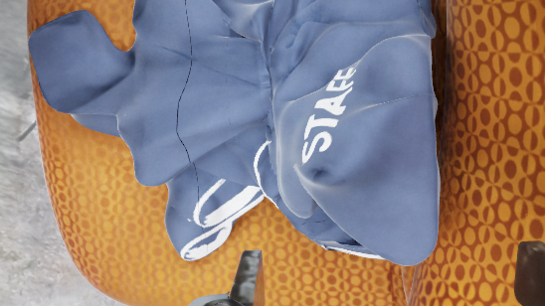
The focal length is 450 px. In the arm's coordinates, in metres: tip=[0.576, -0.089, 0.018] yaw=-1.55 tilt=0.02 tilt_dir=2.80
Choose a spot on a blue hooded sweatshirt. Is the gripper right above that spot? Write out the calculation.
Blue hooded sweatshirt: pixel (291, 42)
Spot straight below the gripper: (350, 185)
Error right in the image ≈ -0.030 m
Error up in the image ≈ 0.080 m
Image right, in the arm's axes = (cos(yaw), sin(yaw)) = (cos(-1.55), sin(-1.55)) = (0.021, -1.000)
Image up, in the arm's axes = (-sin(yaw), cos(yaw)) = (1.000, 0.021)
Move = error right × image right + error up × image up = -0.030 × (0.021, -1.000) + 0.080 × (1.000, 0.021) = (0.079, 0.032) m
Target = tip + move = (0.576, -0.089) + (0.079, 0.032) = (0.655, -0.057) m
Length of the move = √(0.079² + 0.032²) = 0.085 m
Lined up (within 0.02 m)? 0.085 ≥ 0.02, so no
